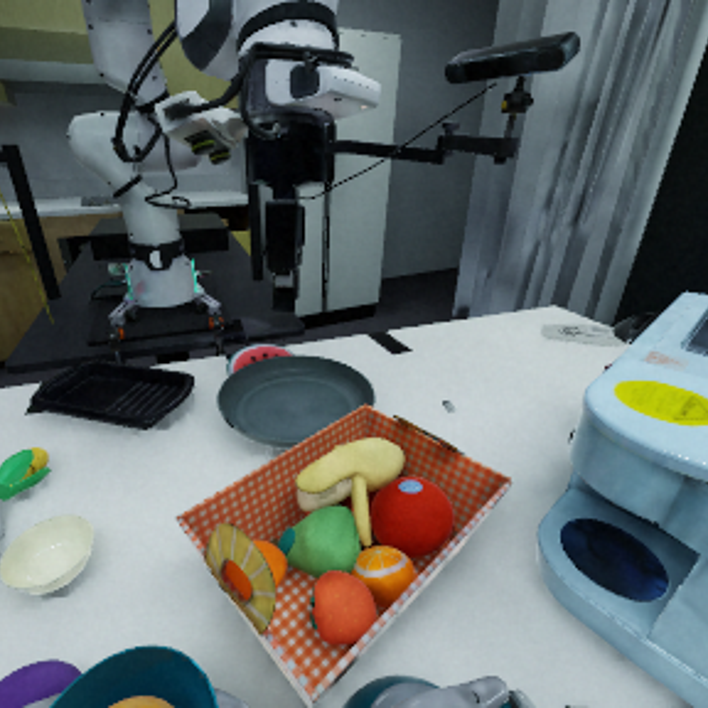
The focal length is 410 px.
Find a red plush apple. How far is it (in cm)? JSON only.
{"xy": [406, 517], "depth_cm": 38.1}
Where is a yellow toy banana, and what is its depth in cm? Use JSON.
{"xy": [374, 465], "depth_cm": 40.9}
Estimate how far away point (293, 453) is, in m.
0.432
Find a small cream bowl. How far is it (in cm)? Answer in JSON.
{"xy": [45, 551], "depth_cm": 42.7}
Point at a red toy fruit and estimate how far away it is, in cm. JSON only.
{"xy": [350, 618], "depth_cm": 32.4}
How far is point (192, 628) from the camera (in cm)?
36.7
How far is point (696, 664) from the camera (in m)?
0.296
